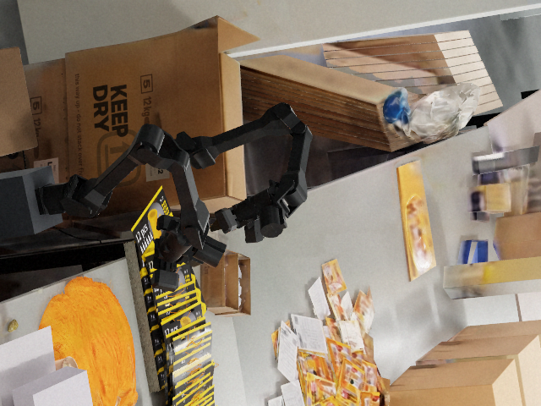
Seen from the camera, the white rectangular packet located at (289, 362) lies at a depth of 519 cm.
The distance from the camera to the spot at pixel (138, 145) comes out to 378 cm.
The photo places the spot at pixel (250, 226) at a depth of 436 cm.
The distance separating the spot at pixel (250, 226) and the white rectangular packet located at (289, 362) is roughly 95 cm.
